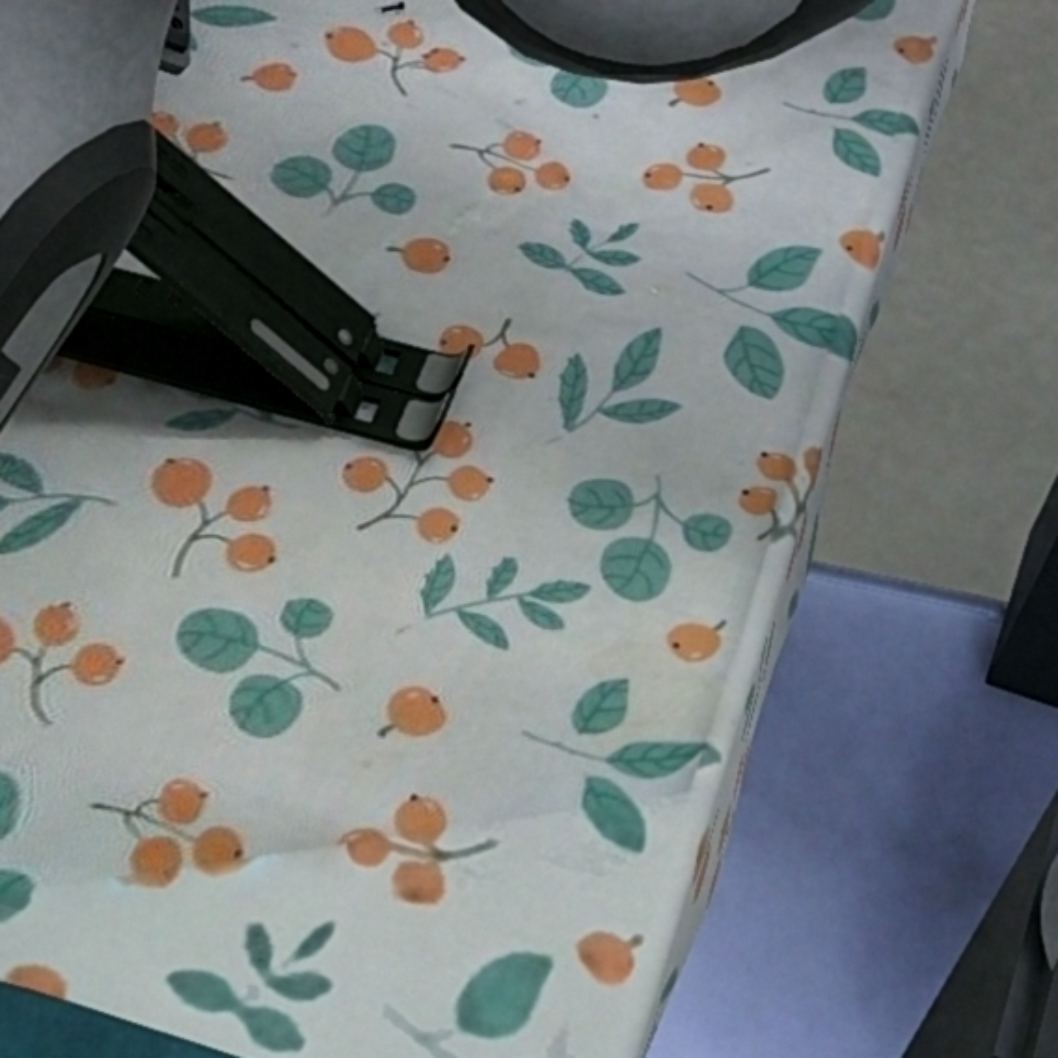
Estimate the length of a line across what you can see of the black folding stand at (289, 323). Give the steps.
Actual size ~ 16.5 cm
Edge pixels: (128, 252), (454, 397)
Size in the image = sqrt((454 - 128)**2 + (397 - 252)**2) = 357 px
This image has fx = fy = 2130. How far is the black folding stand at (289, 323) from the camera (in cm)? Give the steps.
Distance = focal length * actual size / size in the image = 2130 * 16.5 / 357 = 98.4 cm
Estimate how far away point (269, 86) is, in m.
1.11
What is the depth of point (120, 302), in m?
1.01
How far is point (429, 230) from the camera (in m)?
1.05
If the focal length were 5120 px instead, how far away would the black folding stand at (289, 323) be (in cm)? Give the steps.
Distance = focal length * actual size / size in the image = 5120 * 16.5 / 357 = 236.6 cm
